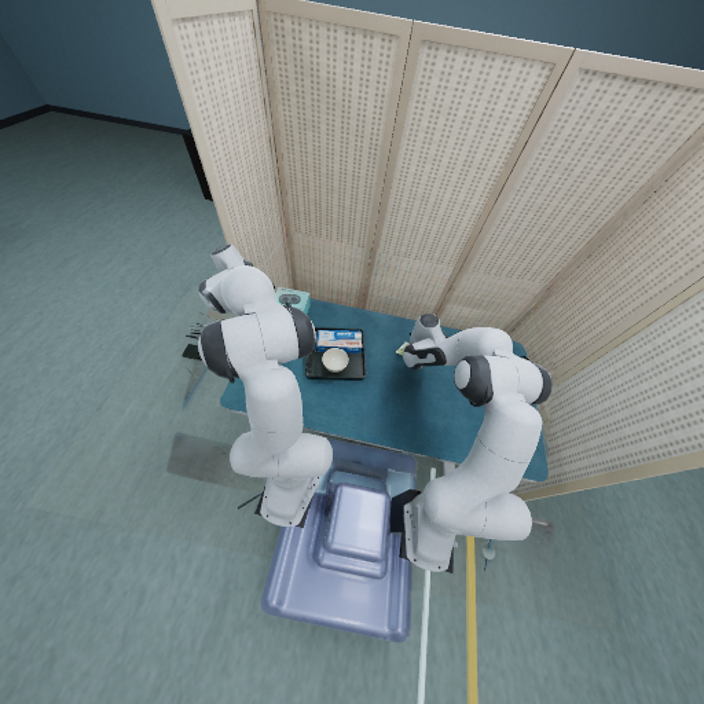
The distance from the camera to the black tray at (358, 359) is 128.1 cm.
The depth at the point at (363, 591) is 107.9 cm.
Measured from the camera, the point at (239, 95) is 89.7 cm away.
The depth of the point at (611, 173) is 100.2 cm.
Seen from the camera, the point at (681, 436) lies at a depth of 77.1 cm.
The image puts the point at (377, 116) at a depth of 99.6 cm.
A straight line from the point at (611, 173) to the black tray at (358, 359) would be 122.4 cm long.
